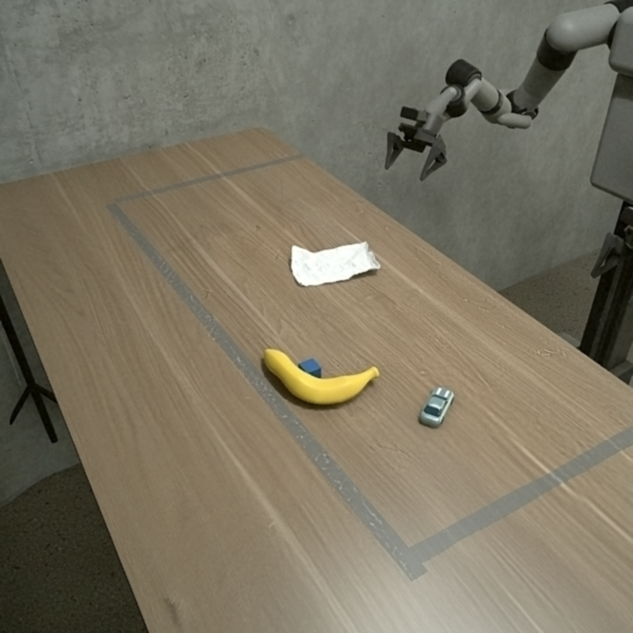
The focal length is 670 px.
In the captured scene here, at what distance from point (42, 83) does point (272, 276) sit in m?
0.726

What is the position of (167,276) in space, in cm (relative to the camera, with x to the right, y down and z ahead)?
(-27.1, -7.3, 122.0)

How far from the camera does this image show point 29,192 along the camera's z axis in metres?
1.494

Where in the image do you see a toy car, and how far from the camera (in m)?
(433, 410), 0.919 m

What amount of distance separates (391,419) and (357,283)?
1.115 feet

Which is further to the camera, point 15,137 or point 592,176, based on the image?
point 592,176

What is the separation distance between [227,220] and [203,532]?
754 millimetres

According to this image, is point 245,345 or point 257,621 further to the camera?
point 245,345

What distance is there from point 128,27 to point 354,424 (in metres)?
1.096

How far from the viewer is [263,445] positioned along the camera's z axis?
893mm

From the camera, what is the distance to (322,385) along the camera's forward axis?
3.090ft

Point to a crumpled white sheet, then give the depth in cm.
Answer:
(330,265), 124.2 cm

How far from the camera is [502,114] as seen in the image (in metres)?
1.660

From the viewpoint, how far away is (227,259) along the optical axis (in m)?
1.266

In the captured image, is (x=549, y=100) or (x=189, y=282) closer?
(x=189, y=282)

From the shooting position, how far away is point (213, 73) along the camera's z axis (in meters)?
1.665

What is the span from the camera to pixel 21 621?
165.7 cm

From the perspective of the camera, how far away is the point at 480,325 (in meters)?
1.100

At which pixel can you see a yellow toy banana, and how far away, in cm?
(334,391), 93.5 cm

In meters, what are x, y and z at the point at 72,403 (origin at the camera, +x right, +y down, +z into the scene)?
(-0.348, 0.124, 0.958)
